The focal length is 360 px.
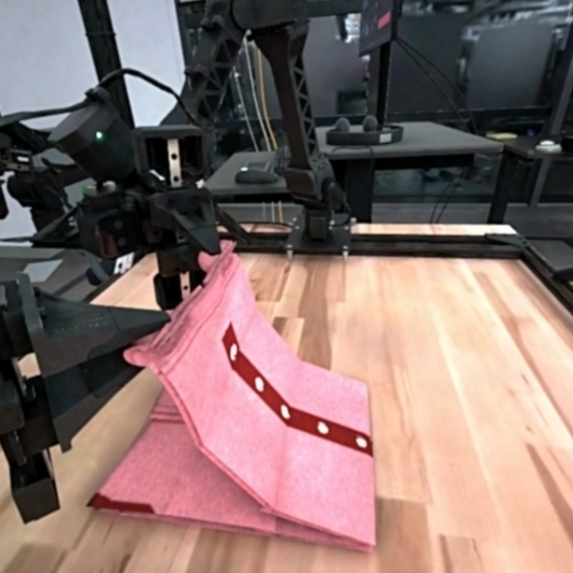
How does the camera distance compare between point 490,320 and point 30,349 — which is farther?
point 490,320

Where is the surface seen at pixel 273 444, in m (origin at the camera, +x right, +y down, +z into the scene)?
(-0.010, 0.124, 0.279)

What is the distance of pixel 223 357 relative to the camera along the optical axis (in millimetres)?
270

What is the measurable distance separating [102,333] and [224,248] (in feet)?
0.499

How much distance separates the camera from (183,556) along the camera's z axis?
0.845ft

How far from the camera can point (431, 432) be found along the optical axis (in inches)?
13.36

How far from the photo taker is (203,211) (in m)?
0.333

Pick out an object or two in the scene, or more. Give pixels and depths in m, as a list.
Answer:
- headphones [346, 138]: 0.942 m
- mouse [264, 175]: 0.953 m
- pink garment [201, 467]: 0.294 m

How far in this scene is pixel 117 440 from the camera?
0.347 meters

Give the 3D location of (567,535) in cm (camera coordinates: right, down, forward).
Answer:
(20.4, 18.0, 25.9)

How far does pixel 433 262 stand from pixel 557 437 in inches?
14.75

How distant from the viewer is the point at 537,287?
560mm

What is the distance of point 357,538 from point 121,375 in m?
0.196

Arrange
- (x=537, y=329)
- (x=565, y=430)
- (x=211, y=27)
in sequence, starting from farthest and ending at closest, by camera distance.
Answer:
1. (x=537, y=329)
2. (x=211, y=27)
3. (x=565, y=430)

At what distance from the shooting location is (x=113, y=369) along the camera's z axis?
0.200 m

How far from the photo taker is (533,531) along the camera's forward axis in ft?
0.859

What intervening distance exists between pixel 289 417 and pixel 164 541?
0.427ft

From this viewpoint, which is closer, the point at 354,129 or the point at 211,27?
the point at 211,27
